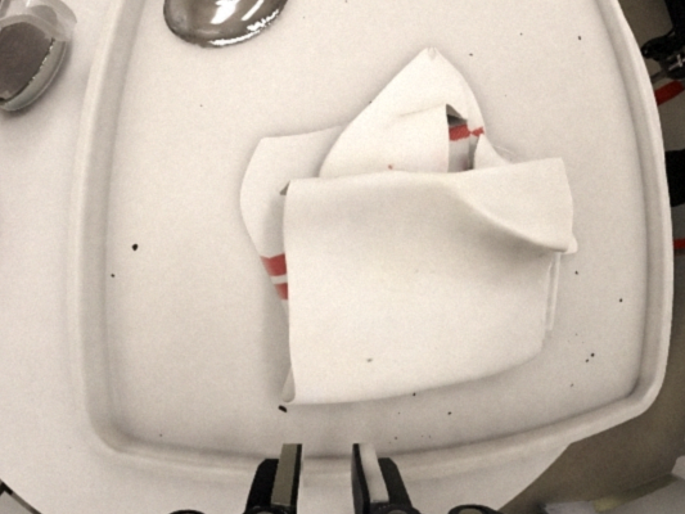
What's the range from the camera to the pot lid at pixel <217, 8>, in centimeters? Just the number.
18.5
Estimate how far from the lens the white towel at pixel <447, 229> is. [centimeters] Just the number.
15.3
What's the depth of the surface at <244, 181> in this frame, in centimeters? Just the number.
19.7
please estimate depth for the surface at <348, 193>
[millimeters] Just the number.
148
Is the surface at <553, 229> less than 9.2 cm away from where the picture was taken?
Nope
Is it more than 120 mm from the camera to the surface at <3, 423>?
Yep
